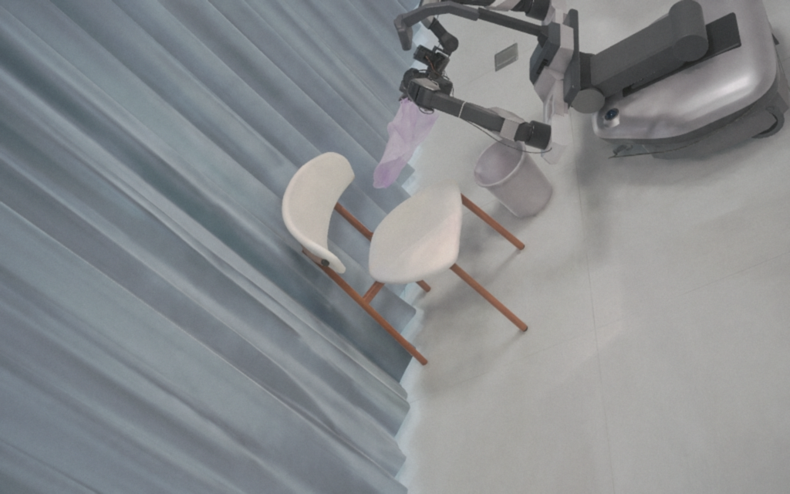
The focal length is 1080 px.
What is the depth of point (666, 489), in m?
3.05
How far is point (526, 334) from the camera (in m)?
3.74
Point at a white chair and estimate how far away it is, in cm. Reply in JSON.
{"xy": [407, 247], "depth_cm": 367.2}
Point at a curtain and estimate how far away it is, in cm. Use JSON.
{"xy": [61, 186], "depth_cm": 291.3}
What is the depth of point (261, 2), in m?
4.23
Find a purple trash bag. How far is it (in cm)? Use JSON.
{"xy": [405, 124], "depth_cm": 385.7}
